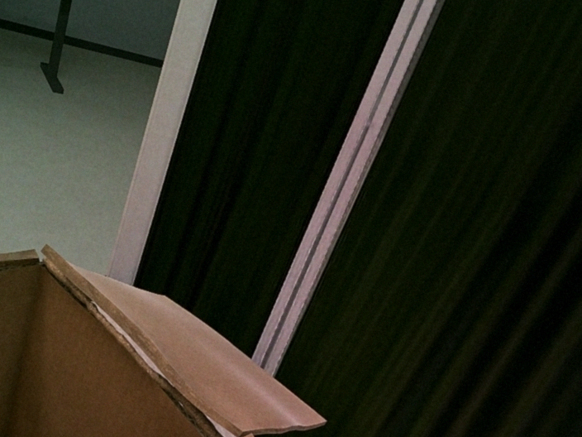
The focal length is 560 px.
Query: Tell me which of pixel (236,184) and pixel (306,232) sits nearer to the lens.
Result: Pixel (306,232).
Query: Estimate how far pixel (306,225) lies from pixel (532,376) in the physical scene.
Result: 387 millimetres.
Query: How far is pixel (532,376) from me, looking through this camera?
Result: 552 millimetres.
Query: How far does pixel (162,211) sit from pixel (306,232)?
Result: 496 millimetres.
